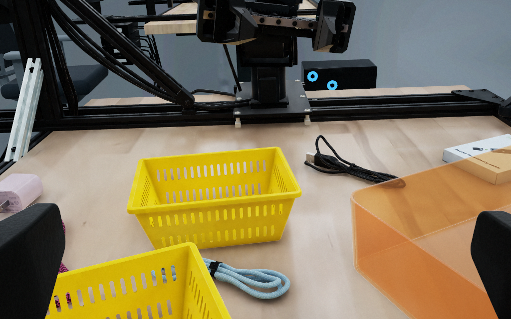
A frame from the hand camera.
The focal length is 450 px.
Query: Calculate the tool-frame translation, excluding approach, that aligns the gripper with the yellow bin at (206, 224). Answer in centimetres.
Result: 4.9 left, then 16.7 down
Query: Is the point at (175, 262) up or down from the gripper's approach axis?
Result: down
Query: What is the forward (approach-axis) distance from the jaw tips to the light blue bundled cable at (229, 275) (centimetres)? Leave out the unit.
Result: 22.4
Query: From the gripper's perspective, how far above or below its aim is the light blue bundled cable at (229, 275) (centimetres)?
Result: 18.7 down
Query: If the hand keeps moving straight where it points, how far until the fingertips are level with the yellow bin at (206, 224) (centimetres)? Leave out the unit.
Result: 27.0
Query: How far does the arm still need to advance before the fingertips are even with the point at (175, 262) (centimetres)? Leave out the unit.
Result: 19.2
